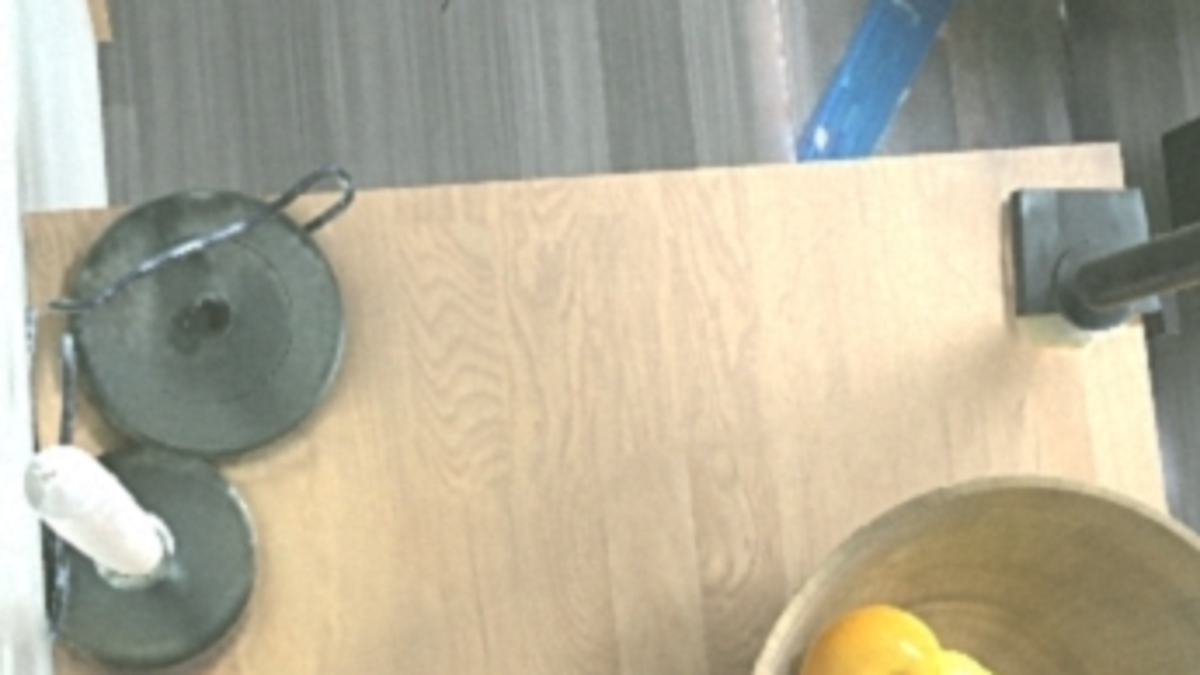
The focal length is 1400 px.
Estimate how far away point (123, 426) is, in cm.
73.2
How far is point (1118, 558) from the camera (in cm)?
73.7
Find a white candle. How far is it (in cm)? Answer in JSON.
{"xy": [60, 471], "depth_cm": 27.0}
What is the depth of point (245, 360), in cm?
73.9
